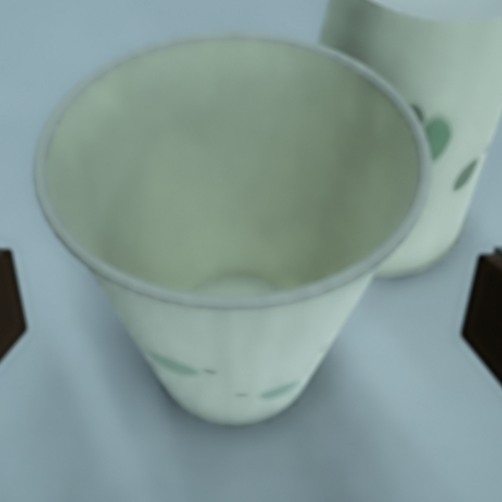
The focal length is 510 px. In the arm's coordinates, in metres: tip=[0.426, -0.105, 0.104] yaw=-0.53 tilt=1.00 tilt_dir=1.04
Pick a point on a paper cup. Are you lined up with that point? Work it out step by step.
Paper cup: pixel (250, 194)
Going straight down, the gripper lands at: (242, 368)
Gap right in the image: about 0.001 m
Gap up in the image: about 0.061 m
Image right, in the arm's axes = (cos(yaw), sin(yaw)) = (cos(-0.53), sin(-0.53)) = (0.863, -0.506)
Image up, in the arm's axes = (-sin(yaw), cos(yaw)) = (0.506, 0.863)
Move = gap right * image right + gap up * image up = 0.001 * (0.863, -0.506) + 0.061 * (0.506, 0.863) = (0.032, 0.052) m
New position = tip + move = (0.426, -0.105) + (0.032, 0.052) = (0.458, -0.053) m
Length of the move = sqrt(0.032^2 + 0.052^2) = 0.061 m
Lined up (within 0.02 m)? 0.061 >= 0.02, so no
